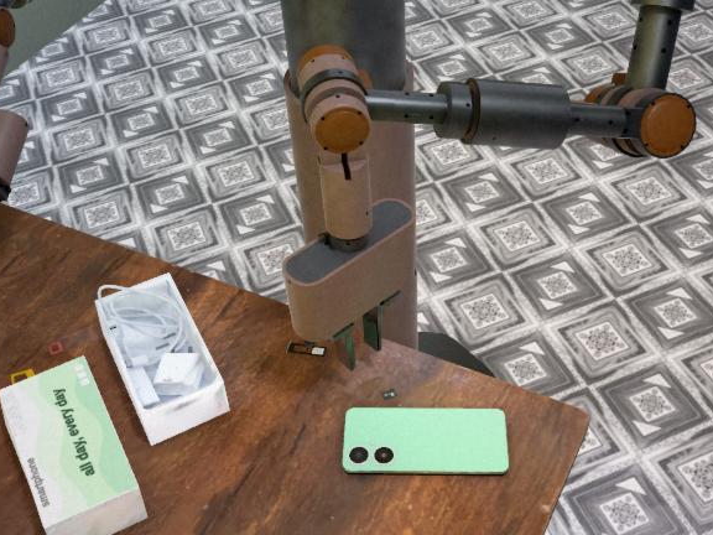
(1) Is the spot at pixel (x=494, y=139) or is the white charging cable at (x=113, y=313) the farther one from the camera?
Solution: Probably the white charging cable at (x=113, y=313).
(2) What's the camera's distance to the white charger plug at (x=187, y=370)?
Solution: Depth: 97.5cm.
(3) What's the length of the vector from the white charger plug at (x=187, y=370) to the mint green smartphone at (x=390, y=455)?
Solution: I get 23.9cm.
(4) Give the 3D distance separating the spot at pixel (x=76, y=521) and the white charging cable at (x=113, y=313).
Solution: It comes to 26.2cm.
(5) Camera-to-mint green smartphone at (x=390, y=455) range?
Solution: Estimated at 91.3cm.
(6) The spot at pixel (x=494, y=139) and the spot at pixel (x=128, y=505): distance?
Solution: Roughly 48.8cm.
